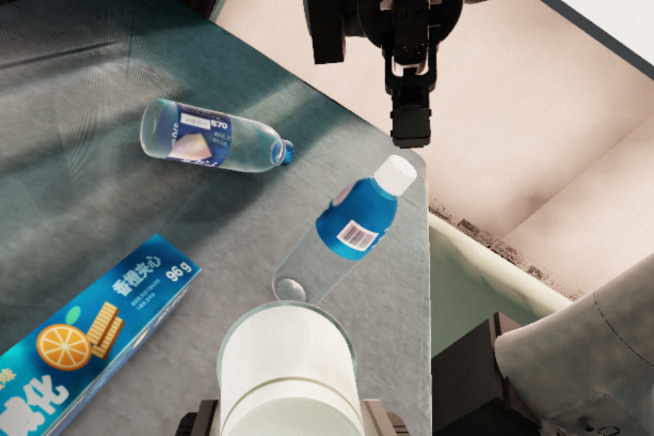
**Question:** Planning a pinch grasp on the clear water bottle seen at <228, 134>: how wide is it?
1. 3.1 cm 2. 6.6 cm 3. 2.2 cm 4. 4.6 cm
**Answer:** 2

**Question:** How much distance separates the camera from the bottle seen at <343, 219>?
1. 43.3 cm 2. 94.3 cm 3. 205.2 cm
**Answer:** 1

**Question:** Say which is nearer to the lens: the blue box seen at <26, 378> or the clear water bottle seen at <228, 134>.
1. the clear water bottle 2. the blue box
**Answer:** 2

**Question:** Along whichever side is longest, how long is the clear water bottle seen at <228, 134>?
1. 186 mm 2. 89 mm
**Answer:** 1

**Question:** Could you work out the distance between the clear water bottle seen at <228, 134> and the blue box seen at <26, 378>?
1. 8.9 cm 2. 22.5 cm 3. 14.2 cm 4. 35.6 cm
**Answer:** 4

